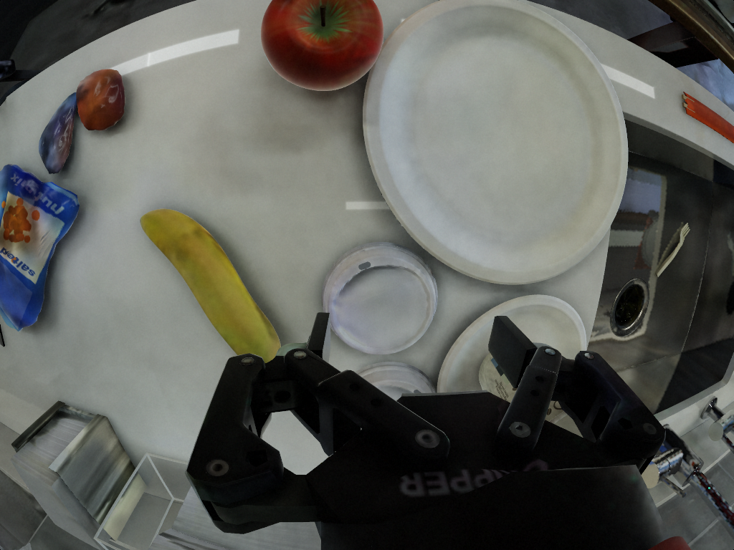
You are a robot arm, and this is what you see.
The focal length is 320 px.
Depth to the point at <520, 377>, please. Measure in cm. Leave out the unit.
13
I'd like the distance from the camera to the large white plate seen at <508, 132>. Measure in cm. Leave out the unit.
20
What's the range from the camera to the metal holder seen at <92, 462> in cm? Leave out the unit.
23
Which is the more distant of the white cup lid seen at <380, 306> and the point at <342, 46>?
white cup lid seen at <380, 306>
